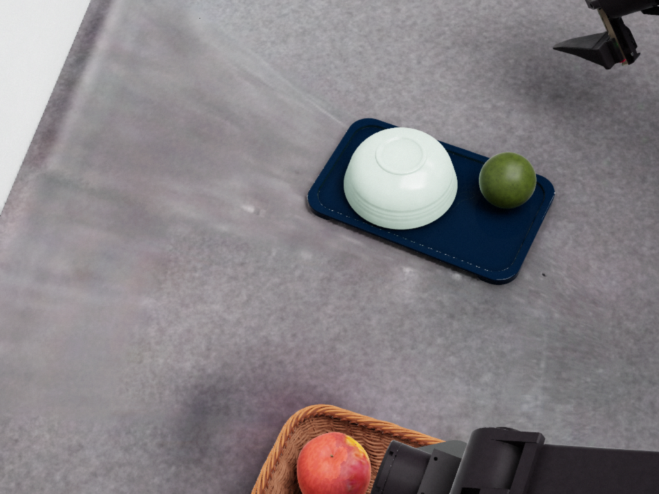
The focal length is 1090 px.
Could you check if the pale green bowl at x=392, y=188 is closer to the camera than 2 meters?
yes
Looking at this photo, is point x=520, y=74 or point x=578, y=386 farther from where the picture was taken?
point x=520, y=74
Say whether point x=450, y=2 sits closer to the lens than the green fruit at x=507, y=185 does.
no
